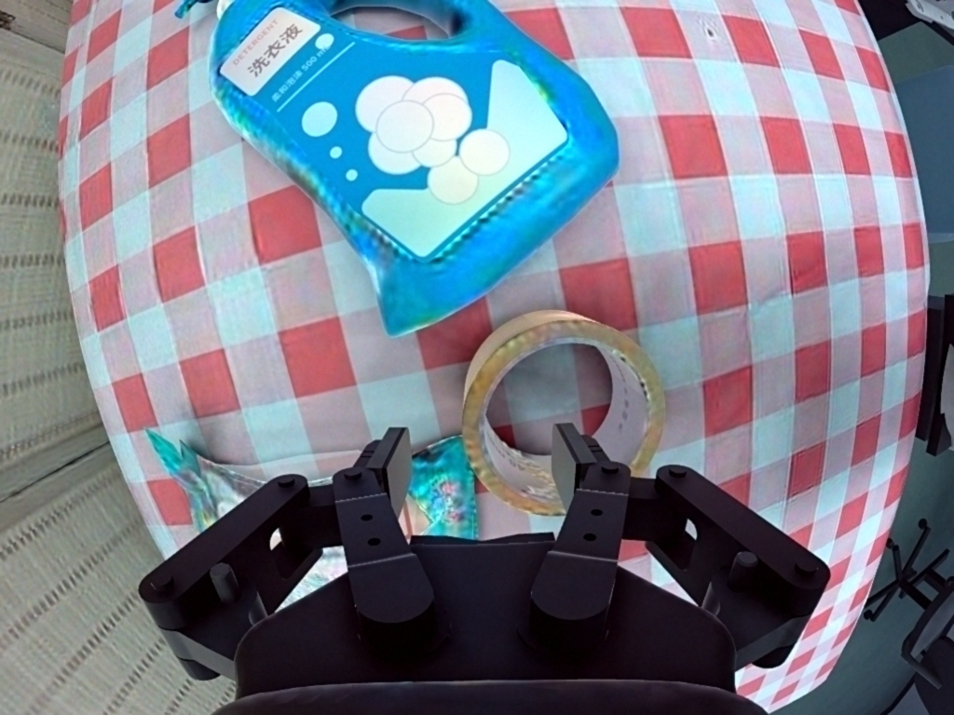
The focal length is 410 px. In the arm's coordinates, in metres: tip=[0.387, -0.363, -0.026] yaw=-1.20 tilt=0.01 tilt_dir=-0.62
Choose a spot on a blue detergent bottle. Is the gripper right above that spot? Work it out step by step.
Blue detergent bottle: pixel (458, 155)
Where the gripper would land: (480, 426)
Error right in the image ≈ -0.006 m
Error up in the image ≈ 0.116 m
Image right, in the arm's axes = (cos(yaw), sin(yaw)) = (cos(-1.20), sin(-1.20)) = (0.362, -0.932)
Image up, in the arm's axes = (-sin(yaw), cos(yaw)) = (0.932, 0.362)
Move = error right * image right + error up * image up = -0.006 * (0.362, -0.932) + 0.116 * (0.932, 0.362) = (0.106, 0.048) m
Goal = tip + move = (0.387, -0.363) + (0.106, 0.048) = (0.493, -0.315) m
Distance to move = sqrt(0.106^2 + 0.048^2) = 0.116 m
Lined up (within 0.02 m)? 0.116 >= 0.02, so no
